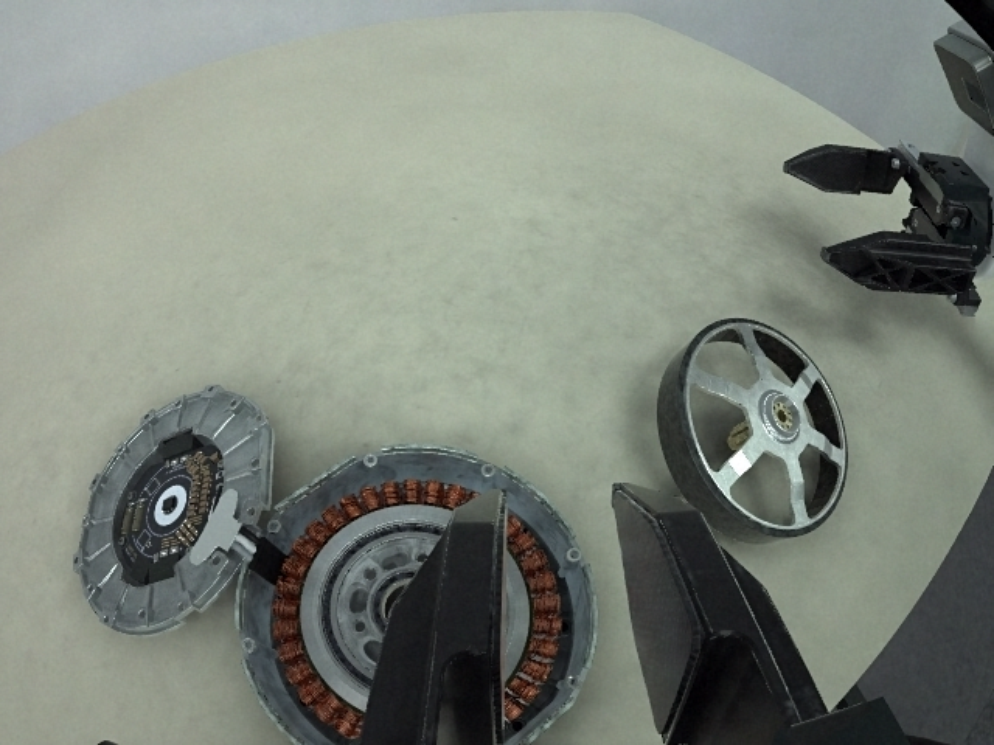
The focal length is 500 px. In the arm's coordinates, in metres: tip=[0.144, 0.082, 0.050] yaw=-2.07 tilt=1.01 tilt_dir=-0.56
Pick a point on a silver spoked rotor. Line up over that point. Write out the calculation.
Silver spoked rotor: at (774, 404)
Where the gripper would land: (532, 563)
Offset right in the image ≈ 0.087 m
Offset up in the image ≈ 0.045 m
Image right, in the arm's axes = (cos(yaw), sin(yaw)) = (cos(-2.07), sin(-2.07)) = (-0.479, -0.878)
Image up, in the arm's axes = (-sin(yaw), cos(yaw)) = (0.878, -0.479)
Move = offset right × image right + offset up × image up = 0.087 × (-0.479, -0.878) + 0.045 × (0.878, -0.479) = (-0.002, -0.098) m
Goal = tip + move = (0.144, 0.082) + (-0.002, -0.098) = (0.142, -0.016) m
Length of the move = √((-0.002)² + (-0.098)²) = 0.098 m
Lined up to begin with (within 0.02 m)? 0.098 ≥ 0.02, so no
